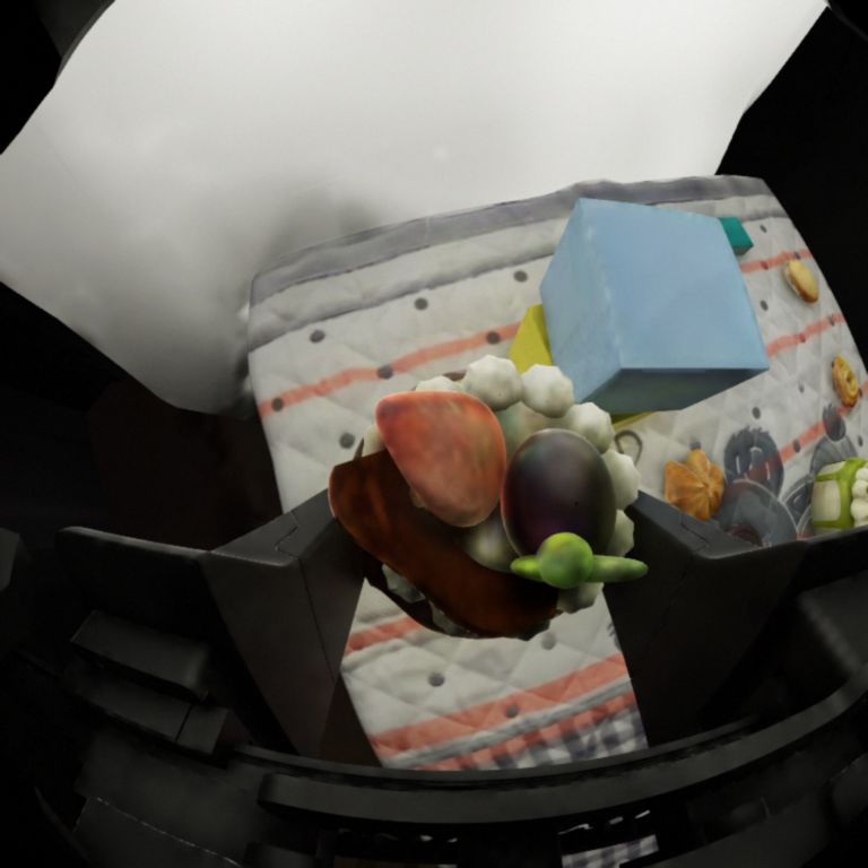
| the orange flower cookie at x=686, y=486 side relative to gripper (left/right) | right |
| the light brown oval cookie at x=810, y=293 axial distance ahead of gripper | 16.6 centimeters |
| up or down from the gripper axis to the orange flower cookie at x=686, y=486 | down |
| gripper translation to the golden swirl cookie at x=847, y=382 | right: 32.7 centimeters, up: 1.3 centimeters and forward: 12.2 centimeters |
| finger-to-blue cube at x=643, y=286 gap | 7.8 centimeters |
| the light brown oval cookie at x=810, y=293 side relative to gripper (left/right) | right |
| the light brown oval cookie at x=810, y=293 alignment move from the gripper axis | right: 30.5 centimeters and up: 7.8 centimeters |
